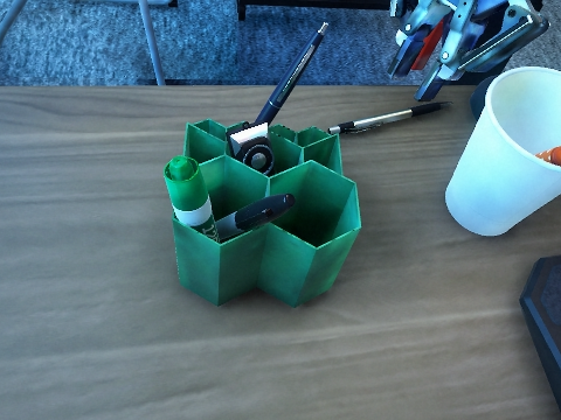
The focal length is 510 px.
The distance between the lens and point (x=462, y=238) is 39 centimetres.
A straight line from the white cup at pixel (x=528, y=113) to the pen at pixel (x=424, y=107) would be 10 centimetres long.
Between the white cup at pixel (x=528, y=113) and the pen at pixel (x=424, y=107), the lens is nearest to the white cup.
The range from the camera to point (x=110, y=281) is 34 centimetres.
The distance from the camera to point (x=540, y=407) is 33 centimetres.
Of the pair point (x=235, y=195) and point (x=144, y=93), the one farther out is point (x=144, y=93).
